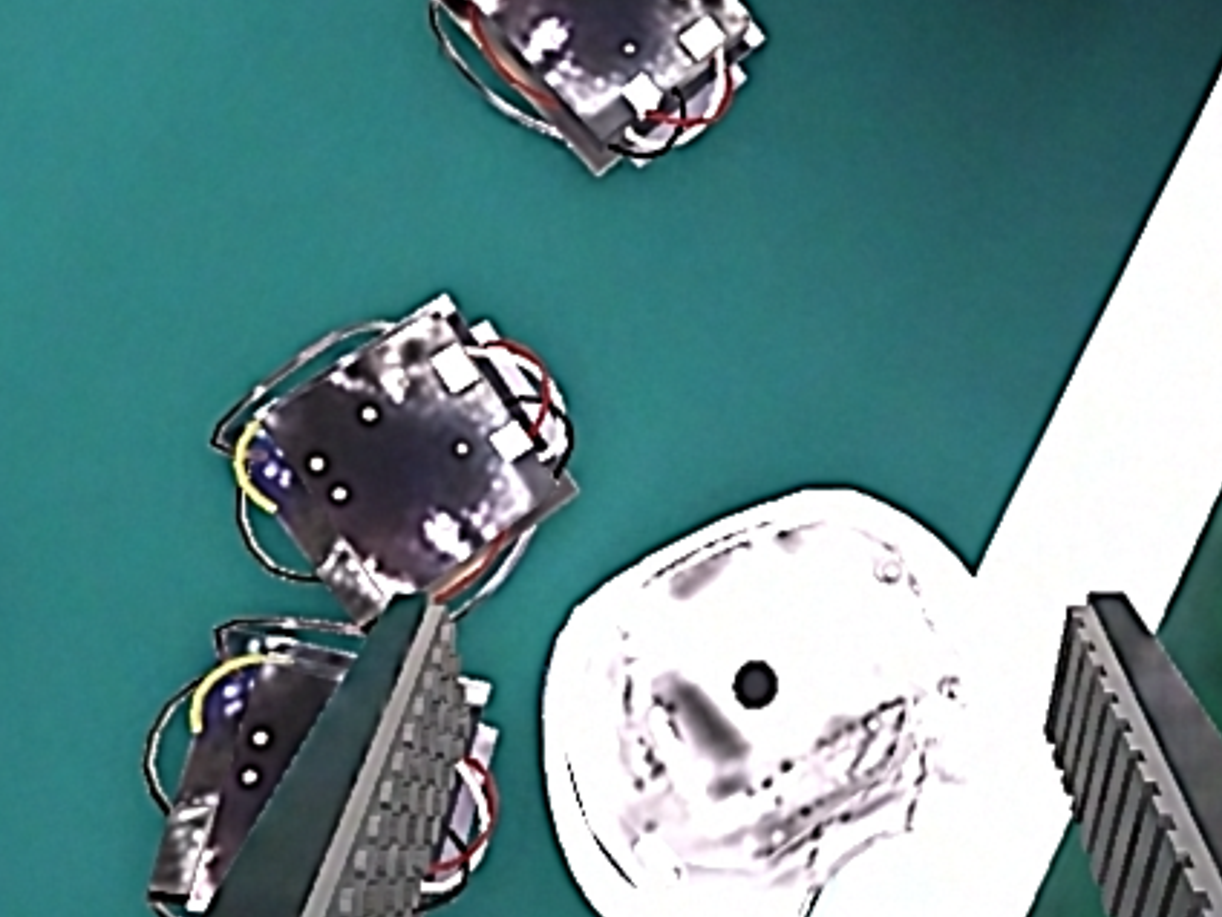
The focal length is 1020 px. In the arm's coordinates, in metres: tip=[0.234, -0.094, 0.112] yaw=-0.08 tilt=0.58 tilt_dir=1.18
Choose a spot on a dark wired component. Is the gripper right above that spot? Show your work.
Dark wired component: at (626, 53)
Going straight down, the gripper lands at: (679, 563)
Gap right in the picture ≈ -0.013 m
Gap up in the picture ≈ 0.105 m
Picture right, in the arm's axes = (cos(yaw), sin(yaw)) = (cos(-0.08), sin(-0.08)) = (0.997, -0.080)
Picture up, in the arm's axes = (-sin(yaw), cos(yaw)) = (0.080, 0.997)
Move = gap right × picture right + gap up × picture up = -0.013 × (0.997, -0.080) + 0.105 × (0.080, 0.997) = (-0.005, 0.106) m
Goal = tip + move = (0.234, -0.094) + (-0.005, 0.106) = (0.229, 0.012) m
Distance to move = √((-0.005)² + 0.106²) = 0.106 m
Lined up (within 0.02 m)? 0.106 ≥ 0.02, so no
